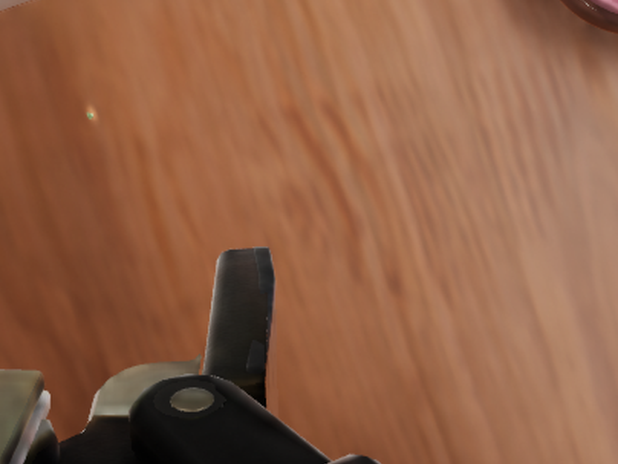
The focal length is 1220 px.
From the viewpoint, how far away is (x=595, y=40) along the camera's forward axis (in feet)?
1.040

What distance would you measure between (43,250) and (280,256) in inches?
2.44

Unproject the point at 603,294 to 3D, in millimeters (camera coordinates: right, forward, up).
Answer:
(76, 315, -16)

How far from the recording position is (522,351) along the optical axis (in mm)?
315

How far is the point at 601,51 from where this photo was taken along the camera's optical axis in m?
0.317

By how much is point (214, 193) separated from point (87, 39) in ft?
0.172

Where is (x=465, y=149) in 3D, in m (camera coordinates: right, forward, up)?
(0.041, 0.316, 0.021)

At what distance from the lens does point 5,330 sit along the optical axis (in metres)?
0.316

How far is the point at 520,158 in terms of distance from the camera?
0.316m

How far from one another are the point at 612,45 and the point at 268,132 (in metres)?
0.092

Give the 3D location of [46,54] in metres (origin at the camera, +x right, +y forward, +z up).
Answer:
(-0.069, 0.318, 0.047)

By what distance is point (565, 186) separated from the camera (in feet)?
1.037

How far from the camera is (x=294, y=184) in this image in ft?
1.039

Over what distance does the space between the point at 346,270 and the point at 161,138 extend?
0.059 metres

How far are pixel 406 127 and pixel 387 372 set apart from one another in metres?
0.064

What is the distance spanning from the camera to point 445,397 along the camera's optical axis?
12.39 inches

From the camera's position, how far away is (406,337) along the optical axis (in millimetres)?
315
